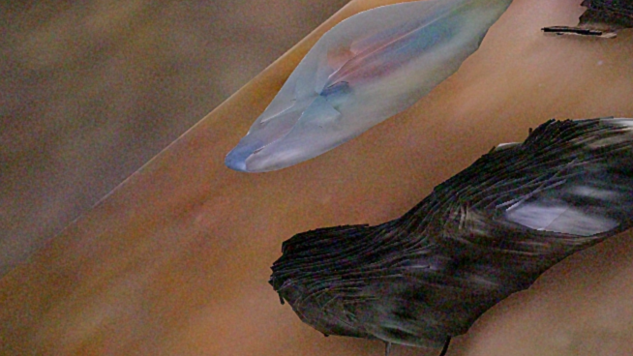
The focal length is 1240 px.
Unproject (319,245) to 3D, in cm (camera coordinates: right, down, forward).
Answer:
(0.1, 2.8, 51.4)

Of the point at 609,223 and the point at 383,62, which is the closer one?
the point at 609,223

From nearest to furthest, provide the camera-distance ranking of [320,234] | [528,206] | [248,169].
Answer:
1. [528,206]
2. [320,234]
3. [248,169]

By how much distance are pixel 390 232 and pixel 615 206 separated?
0.090 metres

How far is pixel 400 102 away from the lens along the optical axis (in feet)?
2.036

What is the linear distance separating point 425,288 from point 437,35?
0.179m

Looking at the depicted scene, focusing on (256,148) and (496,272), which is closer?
(496,272)

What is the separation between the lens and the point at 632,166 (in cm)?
49.2

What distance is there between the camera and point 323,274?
1.635ft

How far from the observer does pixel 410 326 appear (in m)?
0.493

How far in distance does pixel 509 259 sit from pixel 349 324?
71 millimetres

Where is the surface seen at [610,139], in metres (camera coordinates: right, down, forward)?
(0.118, -0.015, 0.494)

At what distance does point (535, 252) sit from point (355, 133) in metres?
0.141

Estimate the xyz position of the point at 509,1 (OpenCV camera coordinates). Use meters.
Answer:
(0.101, -0.092, 0.644)

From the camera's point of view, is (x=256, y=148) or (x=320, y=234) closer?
(x=320, y=234)

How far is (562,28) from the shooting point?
0.627m

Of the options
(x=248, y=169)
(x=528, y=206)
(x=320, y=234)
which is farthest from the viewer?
(x=248, y=169)

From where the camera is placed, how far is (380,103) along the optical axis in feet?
2.022

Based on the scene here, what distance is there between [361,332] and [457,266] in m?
0.050

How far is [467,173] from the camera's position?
1.667ft

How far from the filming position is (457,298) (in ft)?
1.660

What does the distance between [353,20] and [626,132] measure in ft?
0.678

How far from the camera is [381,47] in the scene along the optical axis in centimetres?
63.9
